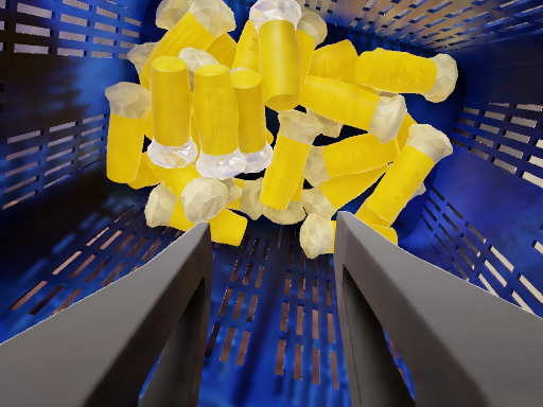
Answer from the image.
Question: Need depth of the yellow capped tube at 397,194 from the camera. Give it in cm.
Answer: About 25.1cm.

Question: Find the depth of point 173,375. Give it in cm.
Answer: Around 9.9cm.

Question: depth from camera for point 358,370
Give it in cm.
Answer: 9.7cm from the camera.

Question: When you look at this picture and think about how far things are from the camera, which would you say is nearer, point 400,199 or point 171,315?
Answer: Point 171,315, it seems.

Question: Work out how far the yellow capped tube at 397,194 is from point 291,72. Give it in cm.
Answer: Straight line: 8.7cm.

